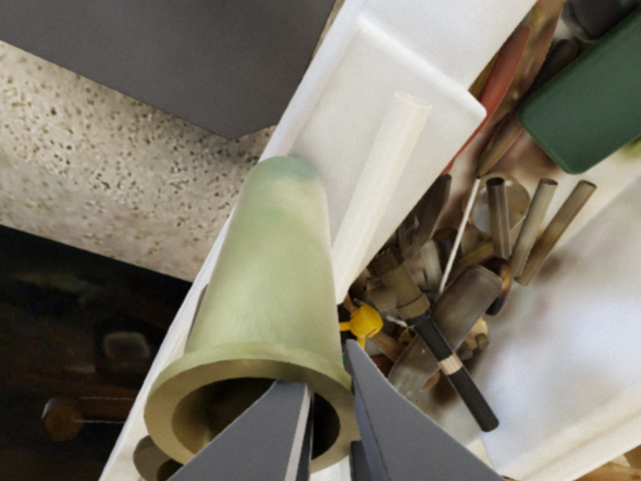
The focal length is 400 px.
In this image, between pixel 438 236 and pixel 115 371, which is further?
pixel 115 371

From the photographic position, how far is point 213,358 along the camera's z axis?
0.082 metres

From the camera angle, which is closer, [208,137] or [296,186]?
[296,186]

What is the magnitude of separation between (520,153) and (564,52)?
8.3cm

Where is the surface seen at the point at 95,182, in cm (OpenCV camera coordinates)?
(-51.3, -13.3, 92.3)

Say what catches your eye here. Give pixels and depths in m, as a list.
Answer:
- brown rod (561,222): 0.368 m
- dark gray wrench (480,282): 0.358 m
- olive sleeve (261,310): 0.099 m

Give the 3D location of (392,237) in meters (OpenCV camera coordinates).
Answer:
(0.069, -0.003, 0.390)

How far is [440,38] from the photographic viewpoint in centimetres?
19.0

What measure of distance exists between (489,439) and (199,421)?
1.168 feet

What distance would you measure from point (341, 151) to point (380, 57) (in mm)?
43

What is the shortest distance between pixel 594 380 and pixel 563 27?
267mm

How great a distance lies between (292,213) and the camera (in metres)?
0.140

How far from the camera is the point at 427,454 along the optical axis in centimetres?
6.0

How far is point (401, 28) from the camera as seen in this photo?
0.188 metres

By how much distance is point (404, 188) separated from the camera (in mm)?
197

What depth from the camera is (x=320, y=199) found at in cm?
16.6

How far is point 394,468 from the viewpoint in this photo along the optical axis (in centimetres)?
5.7

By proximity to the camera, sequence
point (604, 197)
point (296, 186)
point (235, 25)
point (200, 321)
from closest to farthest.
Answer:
point (200, 321) < point (296, 186) < point (604, 197) < point (235, 25)
